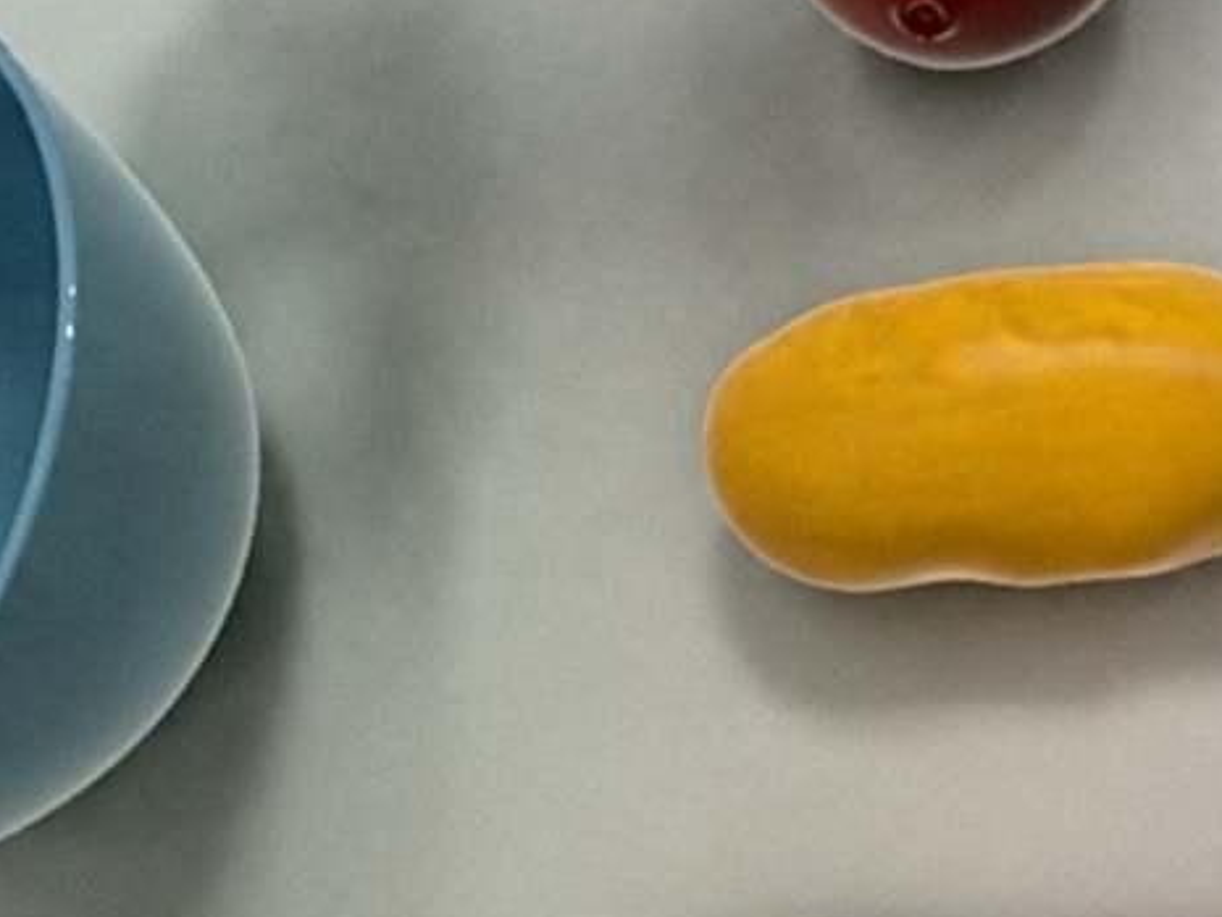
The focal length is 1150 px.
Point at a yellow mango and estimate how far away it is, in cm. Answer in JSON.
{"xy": [892, 413], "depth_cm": 19.0}
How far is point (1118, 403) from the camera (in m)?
0.184
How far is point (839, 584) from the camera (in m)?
0.213
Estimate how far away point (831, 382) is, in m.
0.196
